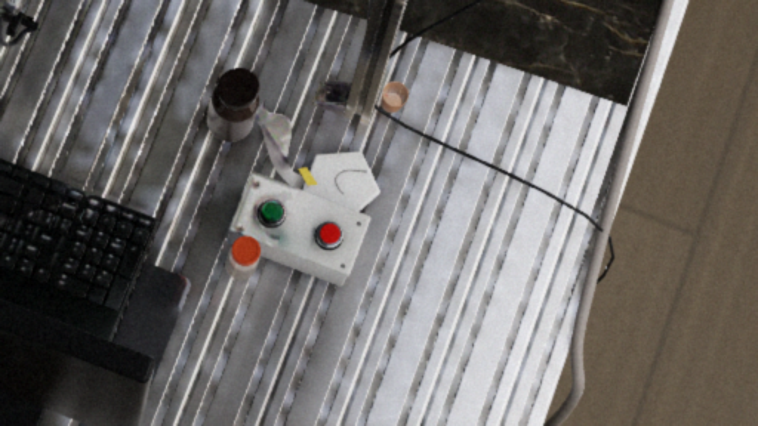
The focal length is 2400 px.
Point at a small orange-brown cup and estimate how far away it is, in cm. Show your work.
Location: (394, 90)
Edges: (394, 81), (394, 112)
Span in pixels = 112 - 81 = 31 px
Physical span ≈ 3.4 cm
Distance from the camera = focal length · physical span / span in pixels = 2400 · 3.4 / 31 = 263.2 cm
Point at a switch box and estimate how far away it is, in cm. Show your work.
Location: (302, 228)
Edges: (238, 206), (358, 252)
Span in pixels = √((358 - 238)² + (252 - 206)²) = 129 px
Physical span ≈ 13.5 cm
Distance from the camera = focal length · physical span / span in pixels = 2400 · 13.5 / 129 = 251.2 cm
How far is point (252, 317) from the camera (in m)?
2.566
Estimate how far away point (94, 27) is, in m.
2.624
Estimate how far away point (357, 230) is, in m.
2.540
